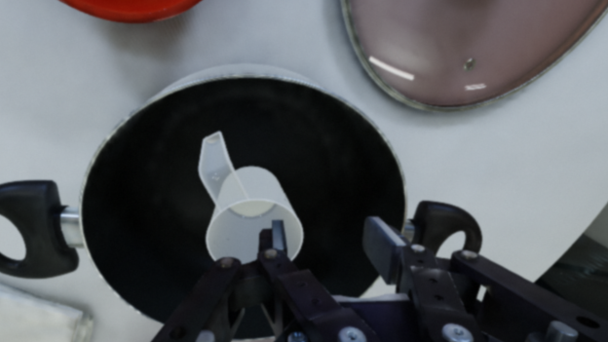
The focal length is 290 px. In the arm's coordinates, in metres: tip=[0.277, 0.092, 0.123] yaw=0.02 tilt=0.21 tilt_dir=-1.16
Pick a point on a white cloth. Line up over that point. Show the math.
White cloth: pixel (11, 320)
Going straight down, the gripper lands at: (286, 146)
Gap right in the image ≈ -0.339 m
Gap up in the image ≈ -0.193 m
Image right, in the arm's axes = (cos(yaw), sin(yaw)) = (cos(0.02), sin(0.02)) = (1.000, 0.020)
Image up, in the arm's axes = (-sin(yaw), cos(yaw)) = (-0.020, 1.000)
Move = gap right * image right + gap up * image up = -0.339 * (1.000, 0.020) + (-0.193) * (-0.020, 1.000) = (-0.335, -0.200) m
Target = tip + move = (0.277, 0.092) + (-0.335, -0.200) = (-0.058, -0.108) m
Length of the move = sqrt((-0.335)^2 + (-0.200)^2) = 0.390 m
Lined up before the move (within 0.02 m)? 0.390 >= 0.02, so no
